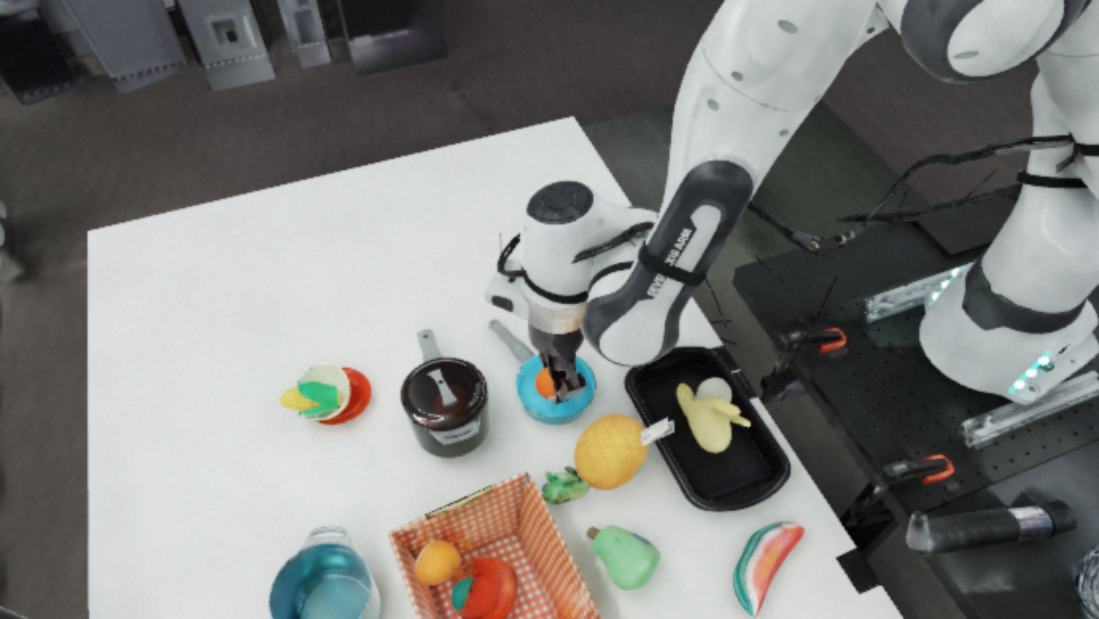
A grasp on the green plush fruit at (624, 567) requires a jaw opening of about 56 mm.
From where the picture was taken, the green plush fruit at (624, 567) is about 859 mm away.
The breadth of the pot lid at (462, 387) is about 111 mm.
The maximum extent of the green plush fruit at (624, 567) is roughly 84 mm.
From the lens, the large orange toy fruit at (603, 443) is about 895 mm away.
